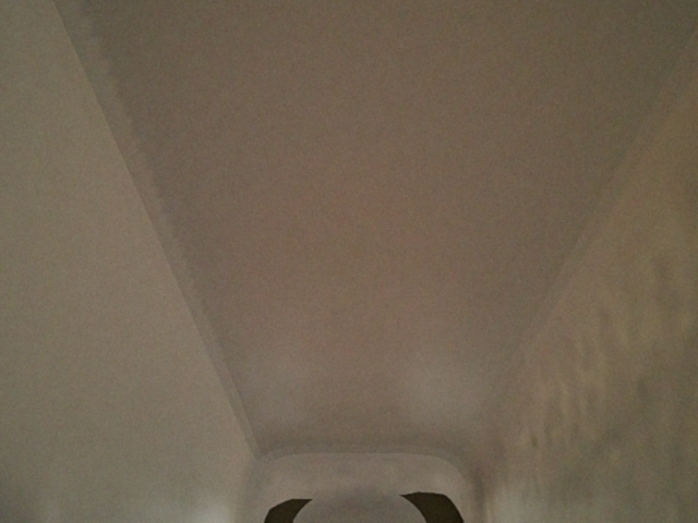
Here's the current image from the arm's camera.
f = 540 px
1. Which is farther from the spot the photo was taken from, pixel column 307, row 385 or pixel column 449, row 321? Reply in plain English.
Pixel column 307, row 385.
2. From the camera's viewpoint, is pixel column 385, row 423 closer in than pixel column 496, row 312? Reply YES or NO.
NO
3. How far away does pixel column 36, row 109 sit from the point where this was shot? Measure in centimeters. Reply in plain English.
Depth: 4.4 centimetres.
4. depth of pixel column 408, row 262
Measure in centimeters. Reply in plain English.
I'd say 7.8 centimetres.
